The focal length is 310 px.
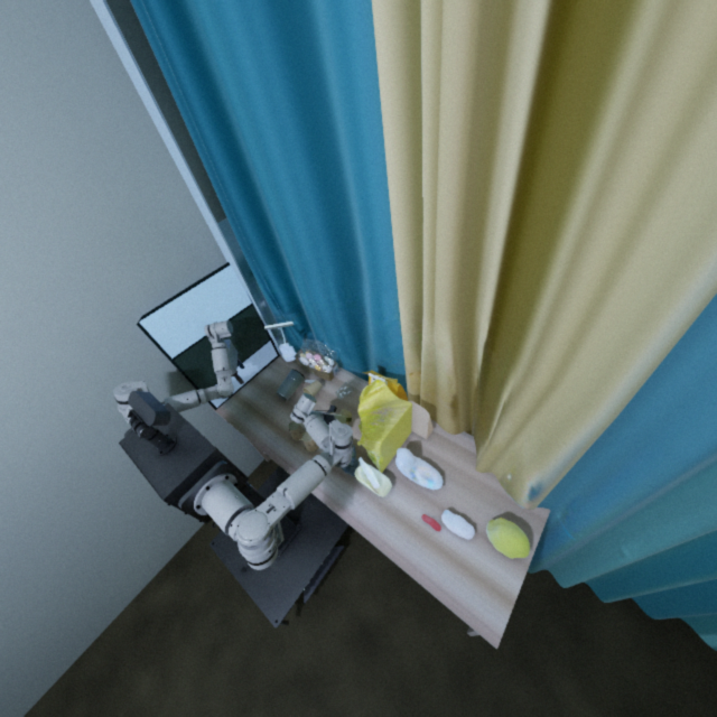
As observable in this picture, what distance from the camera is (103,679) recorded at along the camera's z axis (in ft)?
5.313

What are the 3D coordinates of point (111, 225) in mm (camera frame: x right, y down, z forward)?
(-881, -474, 1122)

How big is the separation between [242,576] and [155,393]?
1.008 m

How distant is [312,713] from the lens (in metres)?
1.422

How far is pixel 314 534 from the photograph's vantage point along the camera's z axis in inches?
65.26

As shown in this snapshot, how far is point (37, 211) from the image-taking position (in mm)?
970

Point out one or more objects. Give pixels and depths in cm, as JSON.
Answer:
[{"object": "yellow plastic bag", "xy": [383, 410], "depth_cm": 130.1}, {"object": "beige block", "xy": [425, 429], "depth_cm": 137.5}, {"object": "clear plastic bag", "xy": [318, 356], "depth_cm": 170.4}]

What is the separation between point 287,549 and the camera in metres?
1.632

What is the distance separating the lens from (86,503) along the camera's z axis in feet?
4.667

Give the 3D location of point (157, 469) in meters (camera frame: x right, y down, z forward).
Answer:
(-0.576, 0.319, 0.900)

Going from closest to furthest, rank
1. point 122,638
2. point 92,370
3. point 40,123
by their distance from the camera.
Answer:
point 40,123
point 92,370
point 122,638

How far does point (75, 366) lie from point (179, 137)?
0.953 m

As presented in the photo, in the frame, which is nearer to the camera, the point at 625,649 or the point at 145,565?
the point at 625,649

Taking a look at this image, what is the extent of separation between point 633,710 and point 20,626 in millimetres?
2637

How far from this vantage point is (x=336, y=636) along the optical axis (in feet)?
5.193

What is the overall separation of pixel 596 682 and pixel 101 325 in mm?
2520

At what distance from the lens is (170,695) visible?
1.538m

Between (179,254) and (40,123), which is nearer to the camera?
(40,123)
